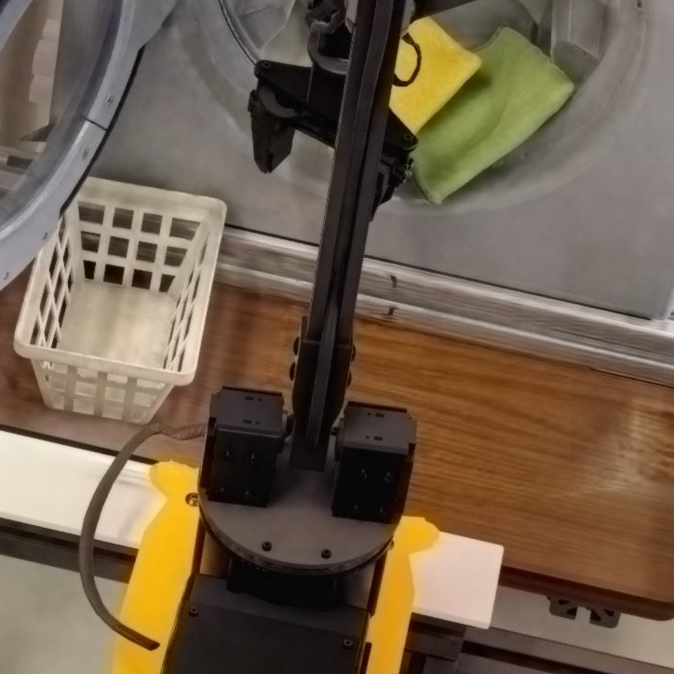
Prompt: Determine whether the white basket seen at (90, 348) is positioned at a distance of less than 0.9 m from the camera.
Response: no

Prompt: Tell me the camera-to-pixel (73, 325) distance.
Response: The depth is 2.0 m.

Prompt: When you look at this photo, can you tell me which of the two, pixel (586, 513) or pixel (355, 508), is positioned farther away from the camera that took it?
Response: Pixel (586, 513), I'd say.

